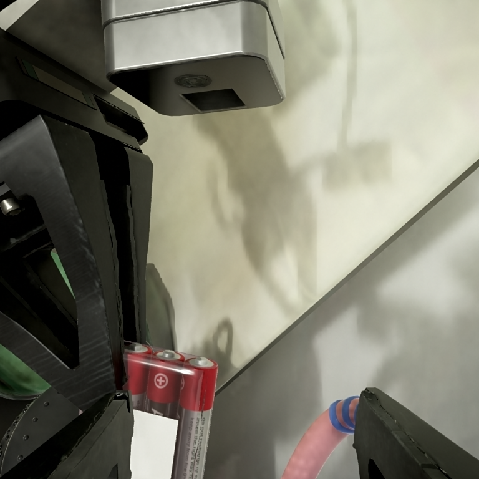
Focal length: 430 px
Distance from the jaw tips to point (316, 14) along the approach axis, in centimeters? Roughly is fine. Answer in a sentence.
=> Ignoring sideways offset, point (316, 14) is ahead of the fingertips along the gripper's axis by 29 cm.
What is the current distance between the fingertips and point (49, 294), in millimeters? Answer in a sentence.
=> The straight-line distance between the gripper tips and point (49, 294) is 89 mm.
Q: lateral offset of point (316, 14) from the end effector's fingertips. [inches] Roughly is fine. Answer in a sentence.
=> With respect to the gripper tips, the lateral displacement of point (316, 14) is 2 in to the right.
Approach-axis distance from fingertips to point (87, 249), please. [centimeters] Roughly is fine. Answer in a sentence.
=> Counting only the direction the gripper points, point (87, 249) is ahead of the jaw tips by 4 cm.
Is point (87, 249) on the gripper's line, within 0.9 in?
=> no
